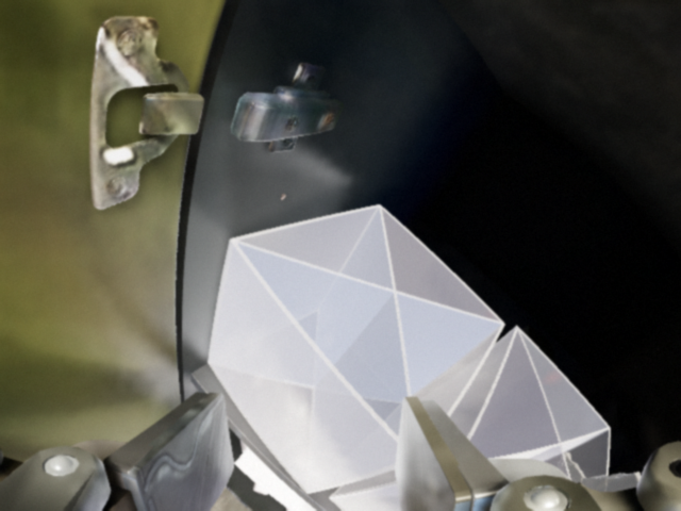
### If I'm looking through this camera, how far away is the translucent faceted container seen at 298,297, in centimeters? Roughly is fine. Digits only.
20

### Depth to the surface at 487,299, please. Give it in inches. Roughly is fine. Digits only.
21

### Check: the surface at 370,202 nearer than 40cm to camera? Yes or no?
yes

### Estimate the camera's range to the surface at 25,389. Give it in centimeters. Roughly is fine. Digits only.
7

